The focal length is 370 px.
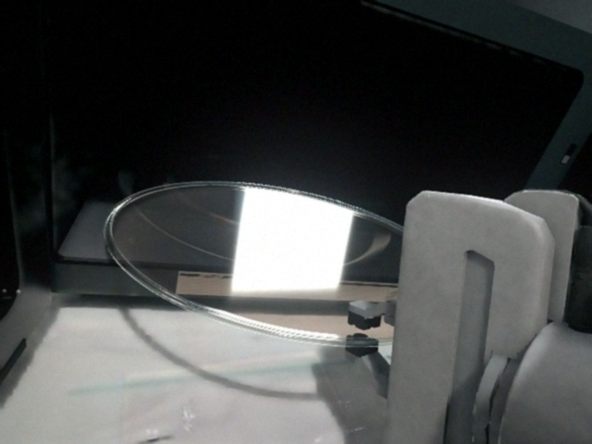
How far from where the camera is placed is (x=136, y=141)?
0.58 meters

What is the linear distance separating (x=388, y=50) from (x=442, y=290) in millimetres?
585

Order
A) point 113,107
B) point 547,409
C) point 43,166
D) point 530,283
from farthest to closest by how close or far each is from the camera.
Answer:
point 113,107 > point 43,166 > point 530,283 > point 547,409

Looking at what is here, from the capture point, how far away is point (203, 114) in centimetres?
67.0

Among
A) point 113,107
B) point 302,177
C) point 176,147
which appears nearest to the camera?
point 113,107

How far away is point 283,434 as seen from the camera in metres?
0.28

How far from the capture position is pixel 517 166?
38.8cm

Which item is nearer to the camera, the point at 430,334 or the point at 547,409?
the point at 547,409

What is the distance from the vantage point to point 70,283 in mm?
313

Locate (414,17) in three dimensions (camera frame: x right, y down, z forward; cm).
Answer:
(8.7, -15.0, 27.4)

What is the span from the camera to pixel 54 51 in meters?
0.24

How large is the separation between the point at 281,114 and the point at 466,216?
1.856 feet

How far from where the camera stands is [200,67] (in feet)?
2.08

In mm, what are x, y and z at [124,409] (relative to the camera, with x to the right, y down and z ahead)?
(-122, 134, 266)

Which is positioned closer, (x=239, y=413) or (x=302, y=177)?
(x=239, y=413)

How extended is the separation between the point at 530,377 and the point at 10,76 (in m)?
0.28

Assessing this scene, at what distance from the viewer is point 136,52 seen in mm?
600

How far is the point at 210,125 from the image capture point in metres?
0.68

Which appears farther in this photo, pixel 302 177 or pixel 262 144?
pixel 262 144

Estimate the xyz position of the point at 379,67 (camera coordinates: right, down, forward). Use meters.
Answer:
(0.154, -0.284, 0.685)

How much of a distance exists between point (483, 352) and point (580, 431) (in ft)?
0.17

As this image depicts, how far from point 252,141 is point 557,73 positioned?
49.1 centimetres

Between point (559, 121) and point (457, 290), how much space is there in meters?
0.27
